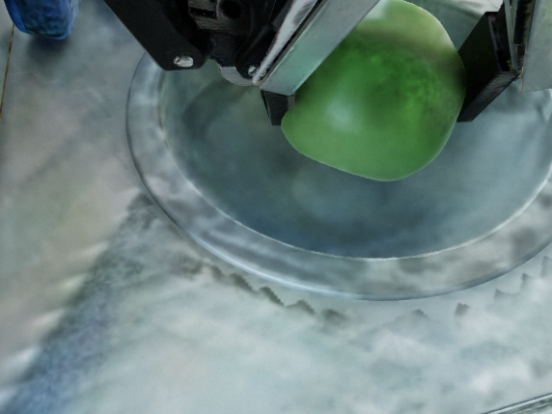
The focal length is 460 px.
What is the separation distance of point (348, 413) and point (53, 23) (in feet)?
0.545

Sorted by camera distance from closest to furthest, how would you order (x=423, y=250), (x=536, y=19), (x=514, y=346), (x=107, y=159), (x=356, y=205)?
(x=536, y=19) < (x=514, y=346) < (x=107, y=159) < (x=423, y=250) < (x=356, y=205)

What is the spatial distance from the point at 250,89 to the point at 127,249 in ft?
0.387

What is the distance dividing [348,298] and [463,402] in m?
0.035

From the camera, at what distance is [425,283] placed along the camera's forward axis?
12.3cm

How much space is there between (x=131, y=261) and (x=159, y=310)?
0.057 ft

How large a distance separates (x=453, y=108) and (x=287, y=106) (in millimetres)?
52

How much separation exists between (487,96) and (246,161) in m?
0.111

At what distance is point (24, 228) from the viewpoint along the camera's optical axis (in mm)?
136

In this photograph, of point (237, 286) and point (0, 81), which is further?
point (0, 81)

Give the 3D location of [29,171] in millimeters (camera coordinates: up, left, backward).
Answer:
(12, 79, -147)

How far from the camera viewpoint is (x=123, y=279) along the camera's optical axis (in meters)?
0.126

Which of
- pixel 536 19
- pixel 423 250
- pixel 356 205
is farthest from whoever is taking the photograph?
pixel 356 205

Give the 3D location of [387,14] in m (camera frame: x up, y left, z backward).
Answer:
(0.058, -0.034, -0.134)

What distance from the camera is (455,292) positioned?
123 millimetres

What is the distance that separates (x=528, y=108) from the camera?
175mm

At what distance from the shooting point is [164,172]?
5.66 inches

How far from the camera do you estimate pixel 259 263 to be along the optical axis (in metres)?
0.126

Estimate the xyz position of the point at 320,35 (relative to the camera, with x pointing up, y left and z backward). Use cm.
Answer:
(3.4, -0.9, -8.9)

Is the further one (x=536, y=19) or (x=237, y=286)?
(x=237, y=286)

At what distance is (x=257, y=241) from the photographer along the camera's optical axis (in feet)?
0.427

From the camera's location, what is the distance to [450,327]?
0.387 ft
